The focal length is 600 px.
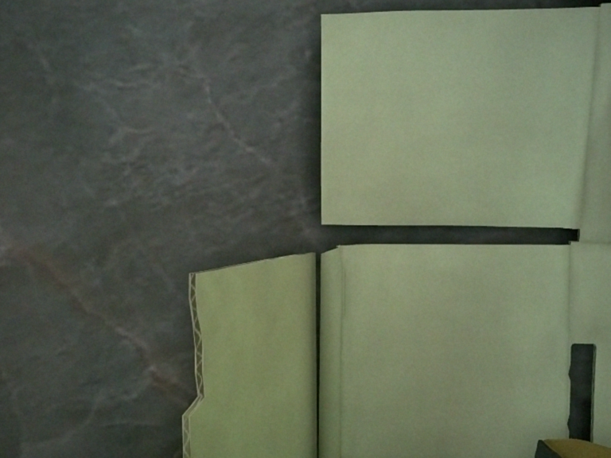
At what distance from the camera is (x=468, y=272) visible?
0.10 meters

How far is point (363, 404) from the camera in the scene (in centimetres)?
10.6

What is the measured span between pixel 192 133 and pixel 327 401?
0.05m

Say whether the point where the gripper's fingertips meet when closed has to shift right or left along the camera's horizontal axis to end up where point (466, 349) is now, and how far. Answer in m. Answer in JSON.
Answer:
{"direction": "right", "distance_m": 0.023}

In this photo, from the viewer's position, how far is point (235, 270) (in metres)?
0.08

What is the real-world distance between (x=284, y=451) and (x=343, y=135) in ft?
0.17

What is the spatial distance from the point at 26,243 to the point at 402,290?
70 mm

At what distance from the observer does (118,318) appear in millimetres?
112

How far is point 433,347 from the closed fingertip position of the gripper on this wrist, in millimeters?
28

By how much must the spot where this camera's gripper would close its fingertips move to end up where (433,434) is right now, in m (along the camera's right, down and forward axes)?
(0.017, -0.001, 0.014)

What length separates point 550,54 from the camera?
98mm

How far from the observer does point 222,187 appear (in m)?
0.11

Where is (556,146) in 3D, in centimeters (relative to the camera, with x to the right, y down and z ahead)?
(4.2, -1.4, 10.1)

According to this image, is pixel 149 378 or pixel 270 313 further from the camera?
pixel 149 378

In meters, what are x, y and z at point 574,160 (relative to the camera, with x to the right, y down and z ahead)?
(0.045, -0.012, 0.101)

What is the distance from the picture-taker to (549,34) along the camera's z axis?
9.7cm

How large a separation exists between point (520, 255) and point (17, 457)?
3.92 inches

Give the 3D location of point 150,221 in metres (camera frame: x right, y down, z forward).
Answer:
(-0.029, -0.001, 0.112)

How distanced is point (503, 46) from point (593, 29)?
14 mm

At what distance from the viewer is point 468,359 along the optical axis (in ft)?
0.34

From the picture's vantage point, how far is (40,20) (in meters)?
0.11
